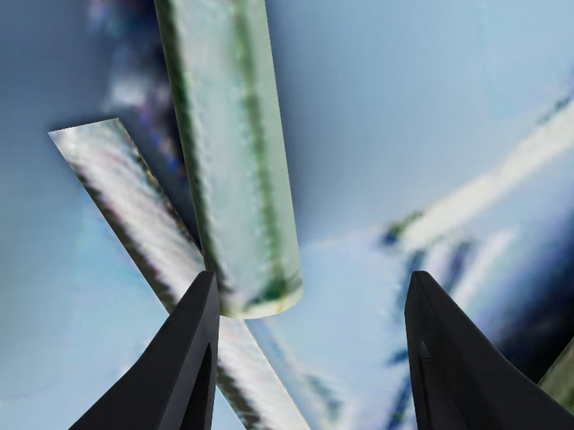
What's the distance to the green bamboo stalk at pixel 232,98 from the camera position in cm?

It's 14.8 cm away.

Depth-wise, which is further back, point 448,344 or the thin split bamboo strip at pixel 104,180?

The farther one is the thin split bamboo strip at pixel 104,180.

What depth would a depth sensor at the camera report for point 211,215 in cm?

16.0 cm.

Distance of point 503,427 from the lens in cm?

7.4 cm from the camera.

is point 487,425 nearer to camera compared to point 202,48
Yes or no?

Yes.

How far off is the green bamboo stalk at pixel 232,98 from the thin split bamboo strip at pixel 104,180 in cm?

About 6.0 cm.

What distance is point 438,418 from the camera at in cm?

About 10.7 cm.

